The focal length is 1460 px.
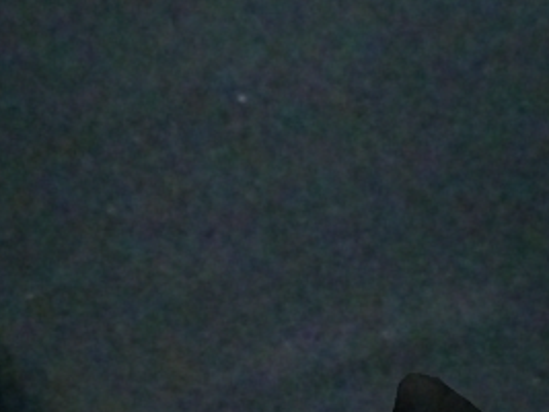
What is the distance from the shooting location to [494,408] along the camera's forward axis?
0.256m

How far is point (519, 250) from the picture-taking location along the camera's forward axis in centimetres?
23.0

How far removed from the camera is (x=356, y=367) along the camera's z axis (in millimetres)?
250

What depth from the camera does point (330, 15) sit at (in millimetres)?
202

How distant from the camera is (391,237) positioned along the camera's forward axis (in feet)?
0.753

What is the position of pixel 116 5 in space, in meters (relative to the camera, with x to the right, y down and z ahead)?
(-0.022, -0.028, 0.202)

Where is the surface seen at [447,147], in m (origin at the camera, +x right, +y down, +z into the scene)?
(0.025, -0.009, 0.217)

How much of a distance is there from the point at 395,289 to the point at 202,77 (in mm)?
51

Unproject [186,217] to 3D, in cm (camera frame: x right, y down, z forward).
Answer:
(-1.4, 0.2, 22.8)

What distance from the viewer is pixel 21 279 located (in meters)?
0.238

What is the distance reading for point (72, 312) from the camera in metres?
0.243

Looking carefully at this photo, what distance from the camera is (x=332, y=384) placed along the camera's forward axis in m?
0.253

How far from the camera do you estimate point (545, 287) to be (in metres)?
0.236
